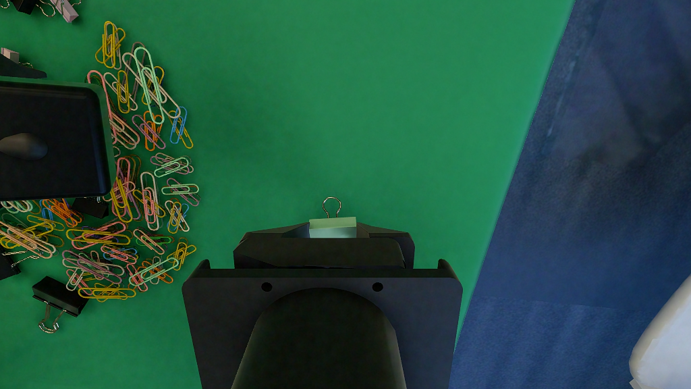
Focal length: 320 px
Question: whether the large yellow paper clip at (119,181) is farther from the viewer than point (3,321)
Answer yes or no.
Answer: No

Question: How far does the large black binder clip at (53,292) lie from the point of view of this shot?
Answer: The depth is 10.3 in.

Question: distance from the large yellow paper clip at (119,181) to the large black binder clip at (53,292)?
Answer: roughly 4.8 in

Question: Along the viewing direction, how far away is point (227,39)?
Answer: Depth: 8.1 in.

